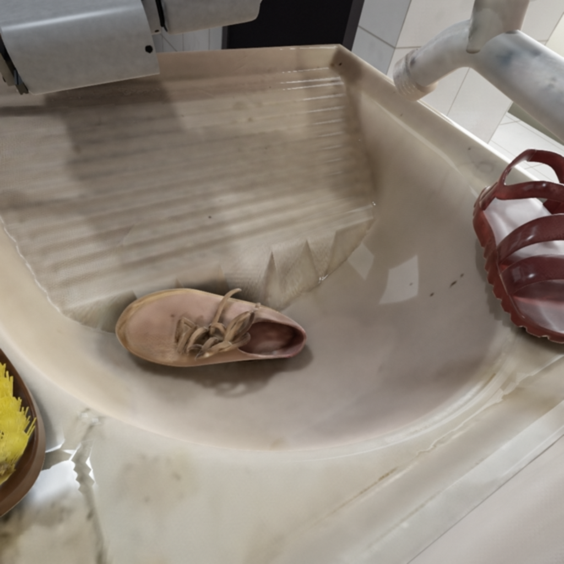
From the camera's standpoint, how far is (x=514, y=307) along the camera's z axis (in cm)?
26.5

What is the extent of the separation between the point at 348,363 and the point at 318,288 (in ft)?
0.38

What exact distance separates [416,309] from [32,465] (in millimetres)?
347

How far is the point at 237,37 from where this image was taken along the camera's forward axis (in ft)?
5.17

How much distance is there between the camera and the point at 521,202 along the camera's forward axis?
13.72 inches

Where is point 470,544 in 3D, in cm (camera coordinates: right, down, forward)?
(5.0, 7.0, 10.7)

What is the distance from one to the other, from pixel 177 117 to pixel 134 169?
7.6cm

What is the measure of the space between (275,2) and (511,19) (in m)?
1.43

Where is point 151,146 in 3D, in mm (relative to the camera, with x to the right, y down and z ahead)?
(-130, -135, 398)

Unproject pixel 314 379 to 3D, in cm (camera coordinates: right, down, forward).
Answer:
(3.2, 9.7, 39.7)

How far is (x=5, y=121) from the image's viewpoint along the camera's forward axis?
13.76 inches

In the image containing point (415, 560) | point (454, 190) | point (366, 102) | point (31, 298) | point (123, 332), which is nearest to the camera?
point (415, 560)

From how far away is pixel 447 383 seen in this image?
28.2 centimetres

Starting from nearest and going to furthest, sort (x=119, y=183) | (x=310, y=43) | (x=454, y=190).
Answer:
(x=119, y=183), (x=454, y=190), (x=310, y=43)

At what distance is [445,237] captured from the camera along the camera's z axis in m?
0.41

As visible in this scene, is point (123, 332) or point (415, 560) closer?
point (415, 560)

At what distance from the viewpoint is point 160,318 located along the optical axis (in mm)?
348

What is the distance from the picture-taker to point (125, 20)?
0.26 m

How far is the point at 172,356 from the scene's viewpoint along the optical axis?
356 millimetres

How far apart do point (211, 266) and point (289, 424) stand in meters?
0.17

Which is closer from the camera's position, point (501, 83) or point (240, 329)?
point (501, 83)

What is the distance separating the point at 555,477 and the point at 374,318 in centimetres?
32.6
